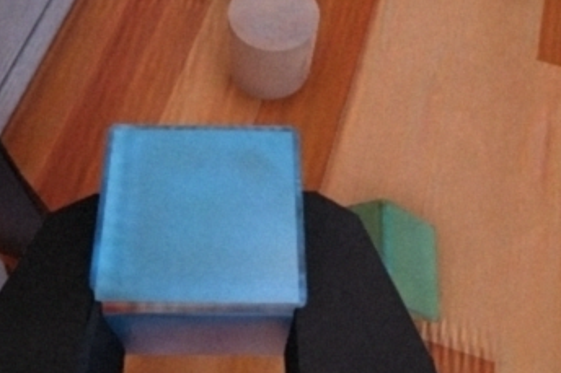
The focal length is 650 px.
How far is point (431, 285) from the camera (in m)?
0.191
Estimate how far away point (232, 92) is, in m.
0.227
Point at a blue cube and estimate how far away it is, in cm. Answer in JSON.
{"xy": [178, 241], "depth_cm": 9.1}
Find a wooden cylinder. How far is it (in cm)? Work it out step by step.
Position in the image: (268, 67)
Edge pixels: (228, 38), (316, 38)
Size in pixels = 316 - 228 = 88 px
Actual size ≈ 2.8 cm
Distance from the camera = focal length * actual size / size in pixels = 650 * 2.8 / 88 = 20.7 cm
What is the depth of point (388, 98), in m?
0.226
